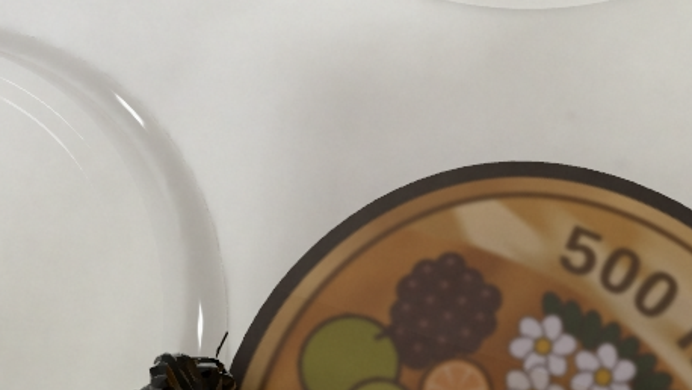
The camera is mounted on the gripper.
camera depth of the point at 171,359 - 0.08 metres
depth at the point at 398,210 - 0.10 metres
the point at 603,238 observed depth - 0.09 metres
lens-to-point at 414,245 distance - 0.10 metres
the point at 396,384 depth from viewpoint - 0.09 metres
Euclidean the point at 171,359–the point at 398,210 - 0.03 metres
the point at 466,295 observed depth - 0.09 metres
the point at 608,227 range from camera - 0.10 metres
